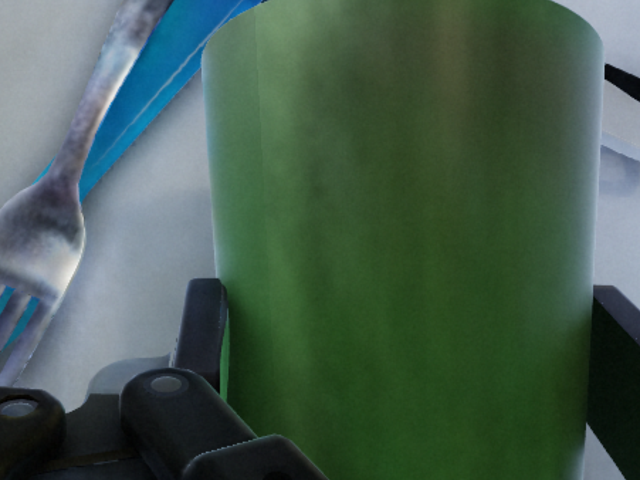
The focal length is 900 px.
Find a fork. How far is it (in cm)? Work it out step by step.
Pixel: (34, 229)
Opposite edges: (1, 208), (83, 256)
Span in the image = sqrt((83 - 1)**2 + (256 - 208)**2) = 95 px
Real span ~ 2.4 cm
Distance from the camera = focal length * real span / span in the image = 900 * 2.4 / 95 = 22.7 cm
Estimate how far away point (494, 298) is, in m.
0.13
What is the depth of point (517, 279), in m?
0.13
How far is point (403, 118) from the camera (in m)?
0.14
